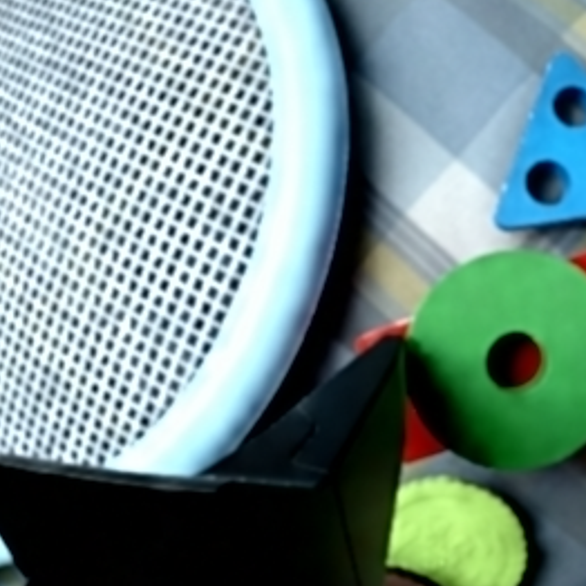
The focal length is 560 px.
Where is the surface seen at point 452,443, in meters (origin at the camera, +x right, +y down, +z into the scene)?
(0.030, 0.030, 0.104)

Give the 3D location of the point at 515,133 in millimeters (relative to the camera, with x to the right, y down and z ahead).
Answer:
(58, -43, 137)

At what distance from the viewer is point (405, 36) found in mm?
145

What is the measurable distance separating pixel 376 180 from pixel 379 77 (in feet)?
0.10

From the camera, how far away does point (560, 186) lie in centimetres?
13.3

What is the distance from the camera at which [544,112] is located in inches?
4.97

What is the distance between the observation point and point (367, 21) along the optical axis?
0.15 m

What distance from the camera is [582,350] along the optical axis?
0.10m

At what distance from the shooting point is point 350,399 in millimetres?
79

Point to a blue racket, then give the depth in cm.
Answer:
[316,97], 13.3 cm

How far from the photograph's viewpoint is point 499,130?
0.452 ft

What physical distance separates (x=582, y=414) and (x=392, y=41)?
0.11 metres

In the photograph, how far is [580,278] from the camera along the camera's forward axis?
9.7 cm
